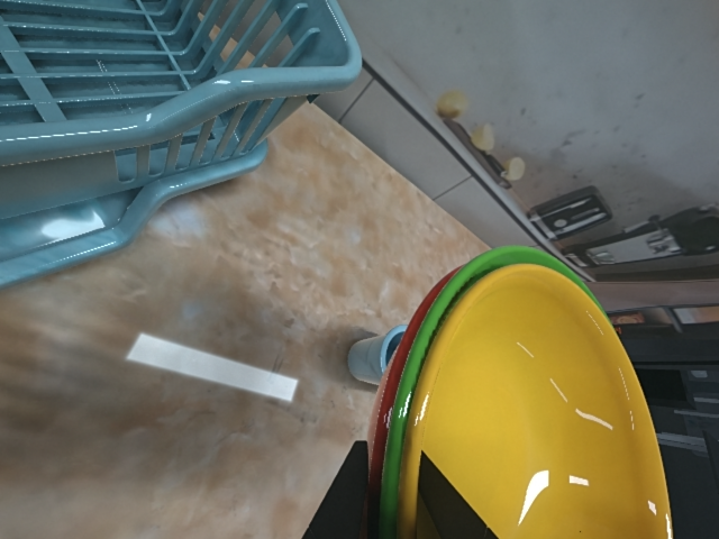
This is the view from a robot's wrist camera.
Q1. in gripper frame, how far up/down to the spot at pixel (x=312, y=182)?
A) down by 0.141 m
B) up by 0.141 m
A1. B

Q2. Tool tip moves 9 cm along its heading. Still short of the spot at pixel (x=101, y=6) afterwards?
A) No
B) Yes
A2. B

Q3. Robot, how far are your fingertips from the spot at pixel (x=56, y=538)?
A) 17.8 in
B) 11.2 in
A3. B

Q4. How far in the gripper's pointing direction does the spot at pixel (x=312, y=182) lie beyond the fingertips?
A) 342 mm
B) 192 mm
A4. A

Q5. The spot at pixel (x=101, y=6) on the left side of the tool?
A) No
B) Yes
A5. B

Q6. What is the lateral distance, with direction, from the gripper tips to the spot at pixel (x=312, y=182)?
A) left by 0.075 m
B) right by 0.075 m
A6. A

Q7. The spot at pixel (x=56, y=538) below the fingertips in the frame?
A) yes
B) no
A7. A

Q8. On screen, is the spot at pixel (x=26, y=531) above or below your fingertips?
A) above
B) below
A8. B

